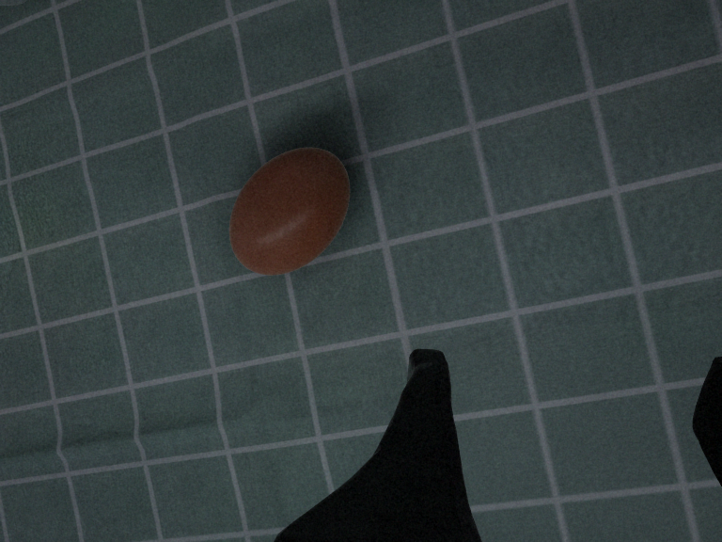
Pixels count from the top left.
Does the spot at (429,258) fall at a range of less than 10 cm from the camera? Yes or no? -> No.
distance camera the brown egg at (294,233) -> About 21.3 cm.
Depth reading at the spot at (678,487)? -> About 21.7 cm.
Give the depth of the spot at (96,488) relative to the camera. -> About 28.4 cm.
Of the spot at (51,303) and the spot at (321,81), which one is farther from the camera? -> The spot at (51,303).
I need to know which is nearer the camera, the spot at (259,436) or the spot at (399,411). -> The spot at (399,411).
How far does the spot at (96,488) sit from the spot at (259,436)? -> About 9.8 cm.
